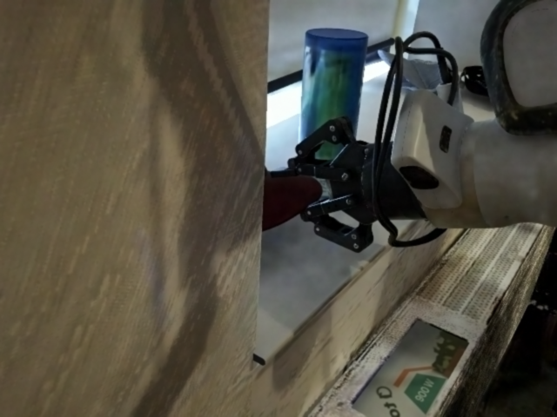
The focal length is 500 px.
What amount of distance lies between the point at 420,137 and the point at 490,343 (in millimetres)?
641

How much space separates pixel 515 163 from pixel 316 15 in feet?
2.654

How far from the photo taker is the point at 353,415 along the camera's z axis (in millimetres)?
582

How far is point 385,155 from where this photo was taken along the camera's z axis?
0.391 m

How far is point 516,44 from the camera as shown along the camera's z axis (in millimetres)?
338

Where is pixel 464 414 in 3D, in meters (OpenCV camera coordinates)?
(0.339, 0.377, 0.912)

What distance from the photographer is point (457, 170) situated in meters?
0.378

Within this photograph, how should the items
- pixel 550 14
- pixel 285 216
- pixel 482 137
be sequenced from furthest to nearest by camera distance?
pixel 285 216 → pixel 482 137 → pixel 550 14

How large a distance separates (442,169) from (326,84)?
0.271 m

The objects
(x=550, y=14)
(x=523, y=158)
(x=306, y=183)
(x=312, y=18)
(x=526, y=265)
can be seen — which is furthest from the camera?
(x=312, y=18)

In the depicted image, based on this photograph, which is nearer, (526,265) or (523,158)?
(523,158)

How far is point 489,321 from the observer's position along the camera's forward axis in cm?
74.1

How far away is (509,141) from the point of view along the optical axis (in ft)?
1.178

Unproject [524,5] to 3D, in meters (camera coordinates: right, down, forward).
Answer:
(0.165, -0.136, 0.335)

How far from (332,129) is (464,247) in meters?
0.561

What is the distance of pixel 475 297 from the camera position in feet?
2.596

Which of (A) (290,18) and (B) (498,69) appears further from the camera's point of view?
(A) (290,18)

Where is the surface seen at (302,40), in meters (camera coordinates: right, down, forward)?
(0.050, -0.355, 1.054)

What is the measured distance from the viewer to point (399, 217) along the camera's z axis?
446mm

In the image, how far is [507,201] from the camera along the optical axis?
36.6 cm

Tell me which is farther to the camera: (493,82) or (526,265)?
(526,265)

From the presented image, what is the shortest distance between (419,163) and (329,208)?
0.151 meters

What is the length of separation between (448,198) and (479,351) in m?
0.465
